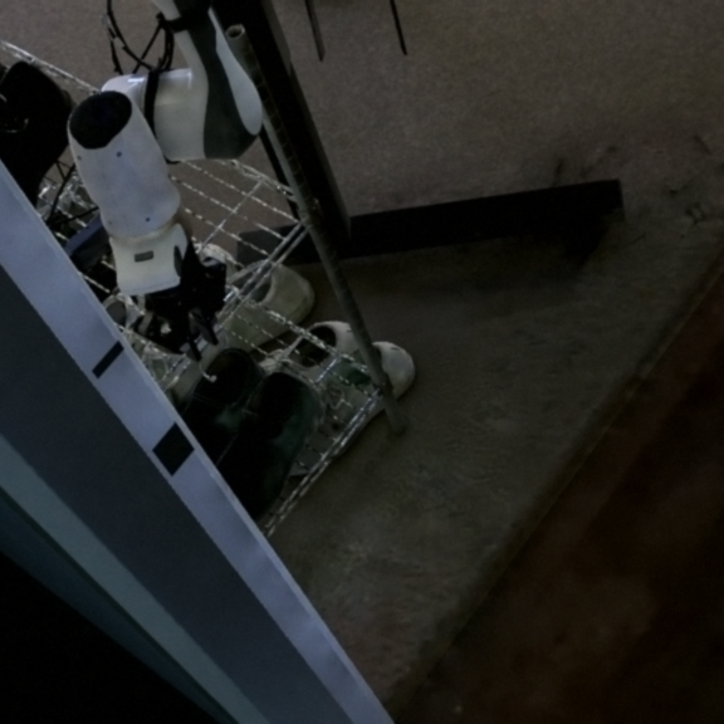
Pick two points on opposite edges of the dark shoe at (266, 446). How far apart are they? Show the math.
Physical span ≈ 10.2 cm
Endpoints: (236, 430), (295, 461)
Apparent span = √((295 - 236)² + (461 - 430)²) = 67 px
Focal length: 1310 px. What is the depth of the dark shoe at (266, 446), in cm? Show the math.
Depth = focal length × physical span / apparent span = 1310 × 10.2 / 67 = 199.4 cm
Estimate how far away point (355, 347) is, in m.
2.174
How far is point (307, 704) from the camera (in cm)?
146.0
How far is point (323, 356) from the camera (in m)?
2.202
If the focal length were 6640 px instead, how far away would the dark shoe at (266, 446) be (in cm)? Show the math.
Depth = focal length × physical span / apparent span = 6640 × 10.2 / 67 = 1010.9 cm
